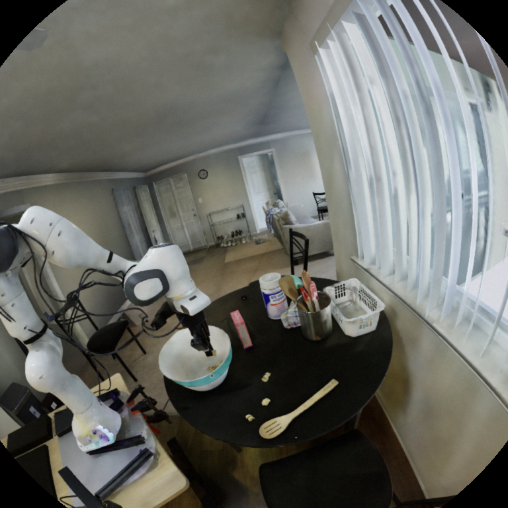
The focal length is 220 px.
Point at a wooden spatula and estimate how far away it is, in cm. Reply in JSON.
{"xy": [287, 418], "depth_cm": 51.6}
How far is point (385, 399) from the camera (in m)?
0.938
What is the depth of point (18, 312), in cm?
29.5
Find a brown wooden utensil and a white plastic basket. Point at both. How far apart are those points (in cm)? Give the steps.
Brown wooden utensil: pixel (291, 291), depth ≈ 87.5 cm
White plastic basket: pixel (350, 321), depth ≈ 73.9 cm
Offset across the image ≈ 23.4 cm
Depth offset = 87.5 - 73.9 = 13.6 cm
Straight-line distance = √(offset across the image² + depth offset²) = √(23.4² + 13.6²) = 27.1 cm
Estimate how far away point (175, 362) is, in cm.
76.1
